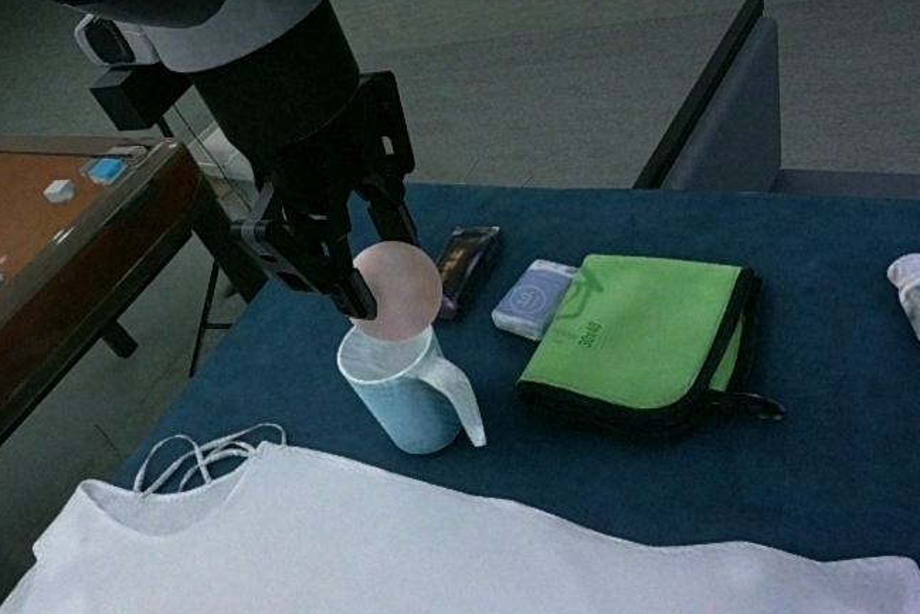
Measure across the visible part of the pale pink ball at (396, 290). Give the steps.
Real size ~ 5.9 cm
Edge pixels: (394, 341), (399, 242)
Apparent size = sqrt((399 - 394)**2 + (341 - 242)**2) = 99 px
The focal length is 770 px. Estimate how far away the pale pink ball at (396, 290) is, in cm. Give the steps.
Depth = focal length * real size / apparent size = 770 * 5.9 / 99 = 45.9 cm
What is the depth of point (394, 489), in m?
0.62
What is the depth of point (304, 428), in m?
0.70
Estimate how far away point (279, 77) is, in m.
0.34
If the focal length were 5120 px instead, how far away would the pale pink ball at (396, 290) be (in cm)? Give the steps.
Depth = focal length * real size / apparent size = 5120 * 5.9 / 99 = 305.1 cm
